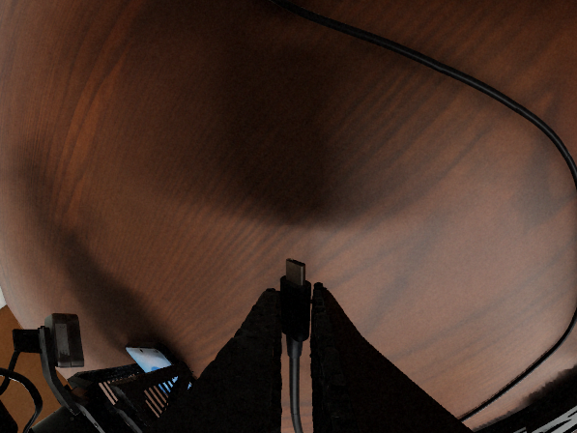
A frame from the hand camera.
the black cable seen at [362, 35] camera range: 87 millimeters
the cable plug seen at [290, 284] camera range: 89 millimeters
the point at [313, 58] minus the point at [274, 335] depth: 38 millimeters
less depth (the point at [2, 324] vs the point at [307, 408]): the point at [307, 408]
